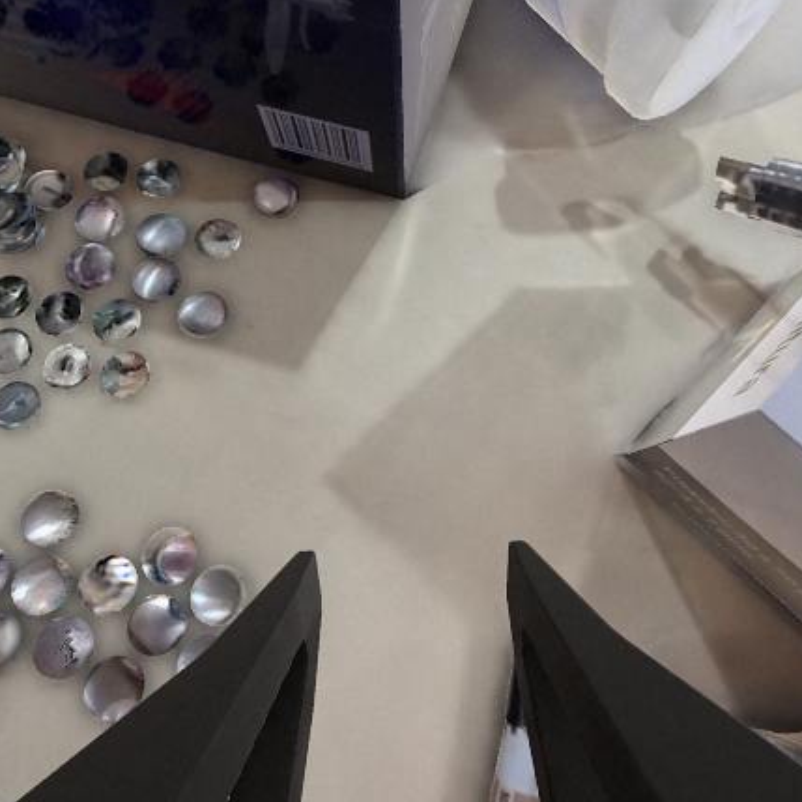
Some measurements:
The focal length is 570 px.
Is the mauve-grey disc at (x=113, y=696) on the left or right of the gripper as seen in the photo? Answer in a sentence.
The side of the gripper that the mauve-grey disc at (x=113, y=696) is on is the left.
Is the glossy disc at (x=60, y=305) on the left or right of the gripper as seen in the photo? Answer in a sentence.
The side of the gripper that the glossy disc at (x=60, y=305) is on is the left.
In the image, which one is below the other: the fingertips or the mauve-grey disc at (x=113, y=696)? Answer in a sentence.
In the image, the mauve-grey disc at (x=113, y=696) is below the fingertips.
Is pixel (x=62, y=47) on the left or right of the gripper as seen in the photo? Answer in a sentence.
The side of the gripper that pixel (x=62, y=47) is on is the left.
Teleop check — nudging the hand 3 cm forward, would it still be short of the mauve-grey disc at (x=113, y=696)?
yes
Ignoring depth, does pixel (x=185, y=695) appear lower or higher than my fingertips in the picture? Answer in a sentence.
In the picture, pixel (x=185, y=695) appears lower than the fingertips.
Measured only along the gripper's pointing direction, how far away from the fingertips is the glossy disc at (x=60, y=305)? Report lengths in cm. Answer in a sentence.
Looking down the gripper's axis, the fingertips are behind the glossy disc at (x=60, y=305) by 16.5 cm.
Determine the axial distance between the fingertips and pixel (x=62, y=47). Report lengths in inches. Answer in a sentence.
Pixel (x=62, y=47) lies ahead of the gripper tips, along the gripper axis, by 7.4 in.
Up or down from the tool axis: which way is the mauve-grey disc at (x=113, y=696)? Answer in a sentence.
In the end effector's frame, the vertical direction toward the mauve-grey disc at (x=113, y=696) is down.
